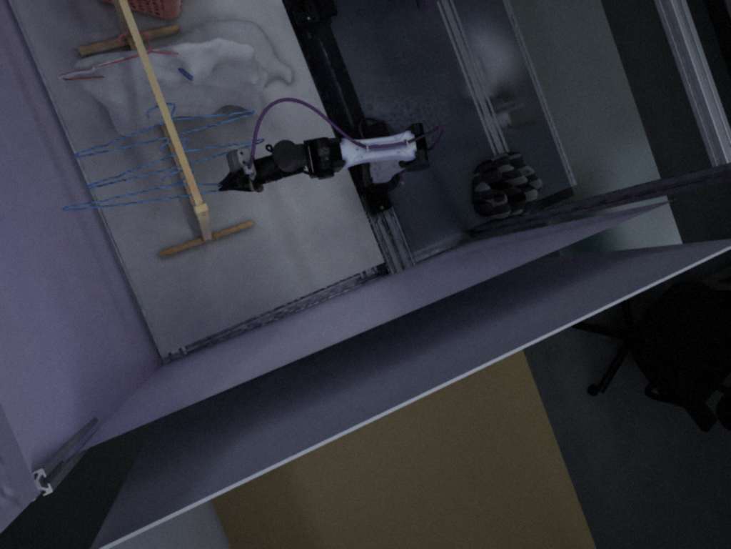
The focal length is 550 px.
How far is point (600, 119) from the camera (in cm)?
200.5
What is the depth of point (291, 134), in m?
1.689
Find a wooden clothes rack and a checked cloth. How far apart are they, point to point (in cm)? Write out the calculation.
Wooden clothes rack: pixel (170, 131), depth ~ 102.6 cm
Checked cloth: pixel (498, 191), depth ~ 174.6 cm
Offset across the image ~ 78.2 cm
Depth offset = 174.6 - 102.6 = 72.0 cm
Straight-line distance = sqrt(offset across the image**2 + depth offset**2) = sqrt(78.2**2 + 72.0**2) = 106.3 cm
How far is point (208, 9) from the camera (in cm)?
163.7
